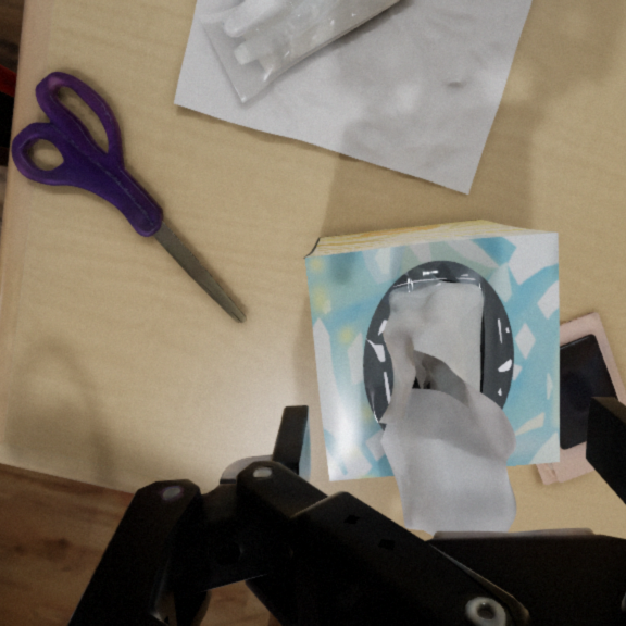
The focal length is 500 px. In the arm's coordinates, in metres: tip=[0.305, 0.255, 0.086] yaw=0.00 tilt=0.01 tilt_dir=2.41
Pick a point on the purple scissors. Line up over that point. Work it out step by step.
Purple scissors: pixel (92, 172)
Spot straight below the gripper: (410, 345)
Error right in the image ≈ -0.195 m
Error up in the image ≈ 0.094 m
Image right, in the arm's axes = (cos(yaw), sin(yaw)) = (cos(0.00), sin(0.00)) = (1.000, 0.000)
Image up, in the arm's axes = (-sin(yaw), cos(yaw)) = (0.000, 1.000)
Move = error right × image right + error up × image up = -0.195 × (1.000, 0.000) + 0.094 × (0.000, 1.000) = (-0.195, 0.094) m
Target = tip + move = (0.305, 0.255) + (-0.195, 0.094) = (0.110, 0.349) m
Distance to move = √((-0.195)² + 0.094²) = 0.216 m
Lined up already (within 0.02 m)? 0.216 ≥ 0.02, so no
